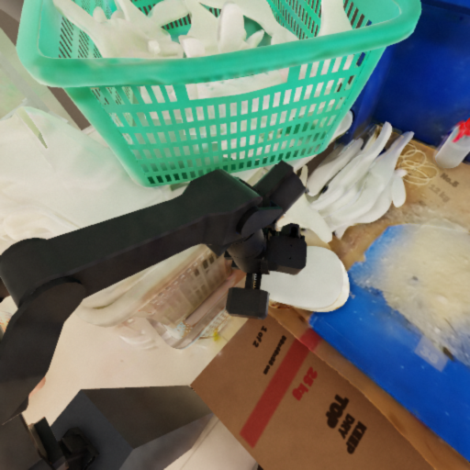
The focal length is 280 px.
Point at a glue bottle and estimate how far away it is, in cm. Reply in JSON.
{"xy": [452, 157], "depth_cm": 57.1}
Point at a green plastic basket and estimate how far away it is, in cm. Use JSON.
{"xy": [240, 95], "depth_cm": 32.2}
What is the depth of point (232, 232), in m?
0.29
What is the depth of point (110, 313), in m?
0.45
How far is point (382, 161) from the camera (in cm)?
58.0
